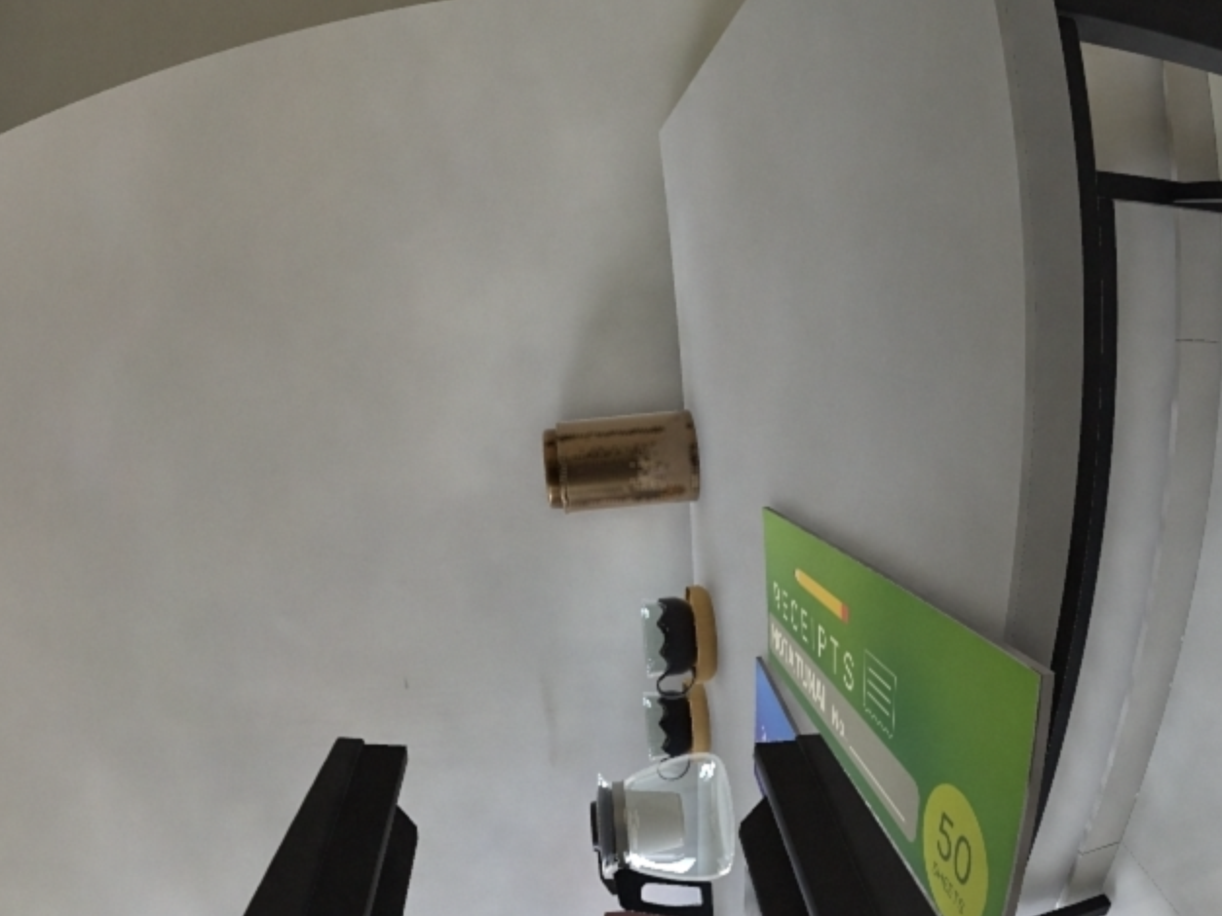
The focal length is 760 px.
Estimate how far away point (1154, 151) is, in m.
0.624
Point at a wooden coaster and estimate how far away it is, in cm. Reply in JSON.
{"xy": [696, 593], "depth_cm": 68.1}
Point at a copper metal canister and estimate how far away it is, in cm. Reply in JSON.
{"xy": [601, 451], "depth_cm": 68.2}
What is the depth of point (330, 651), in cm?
85.6
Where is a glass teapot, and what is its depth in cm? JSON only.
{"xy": [685, 848], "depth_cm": 60.4}
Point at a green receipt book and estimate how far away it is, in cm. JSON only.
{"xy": [905, 743], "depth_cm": 22.3}
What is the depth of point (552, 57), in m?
0.644
